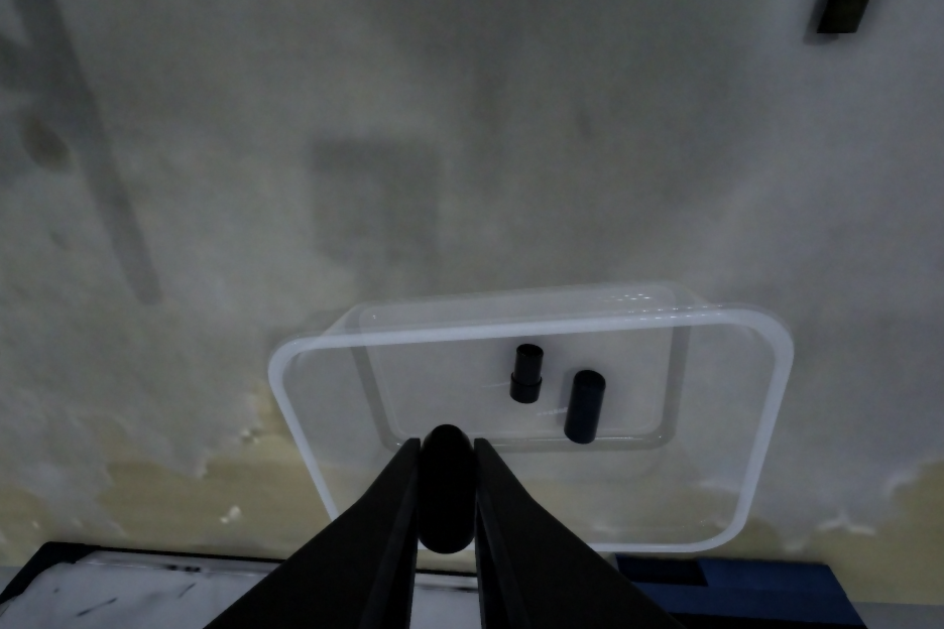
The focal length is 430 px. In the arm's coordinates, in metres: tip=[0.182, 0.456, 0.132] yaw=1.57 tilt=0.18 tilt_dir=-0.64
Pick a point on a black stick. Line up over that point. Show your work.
Black stick: at (836, 15)
Spot straight below the gripper: (470, 296)
Gap right in the picture ≈ 0.099 m
Gap up in the picture ≈ 0.100 m
Picture right, in the arm's axes = (cos(yaw), sin(yaw)) = (cos(1.57), sin(1.57)) = (0.001, 1.000)
Picture up, in the arm's axes = (-sin(yaw), cos(yaw)) = (-1.000, 0.001)
Move = gap right × picture right + gap up × picture up = 0.099 × (0.001, 1.000) + 0.100 × (-1.000, 0.001) = (-0.100, 0.099) m
Target = tip + move = (0.182, 0.456) + (-0.100, 0.099) = (0.082, 0.555) m
Length of the move = √((-0.100)² + 0.099²) = 0.141 m
Lined up before the move (within 0.02 m)? 0.141 ≥ 0.02, so no
